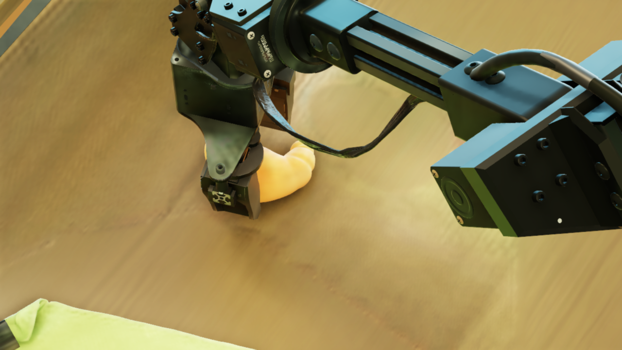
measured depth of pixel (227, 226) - 118.7cm
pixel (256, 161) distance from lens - 112.8cm
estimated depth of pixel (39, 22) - 126.9cm
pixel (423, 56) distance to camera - 91.3cm
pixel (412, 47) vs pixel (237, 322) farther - Pixel (237, 322)
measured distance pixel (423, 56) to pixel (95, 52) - 38.7cm
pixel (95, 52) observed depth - 125.5cm
